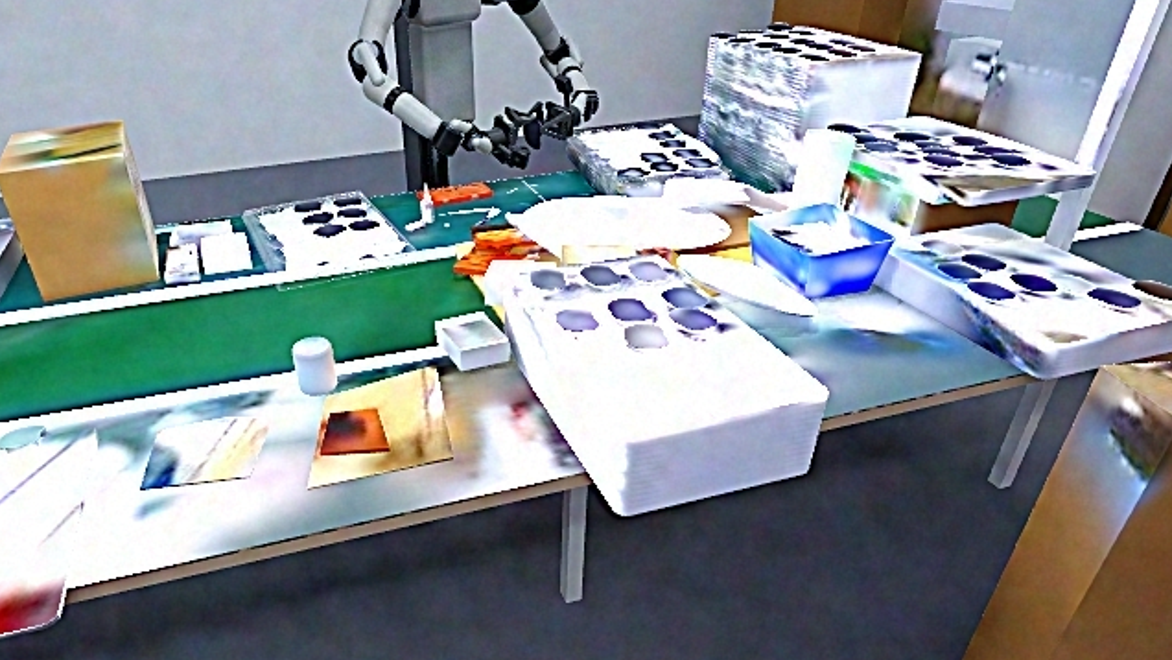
1. Estimate the large carton located at column 78, row 190's real width, not how big it looks in the image. Measure in m. Number only.
0.28
2. Compute the depth of the large carton located at column 78, row 190 in camera coordinates. Measure in m. Number only.
1.54
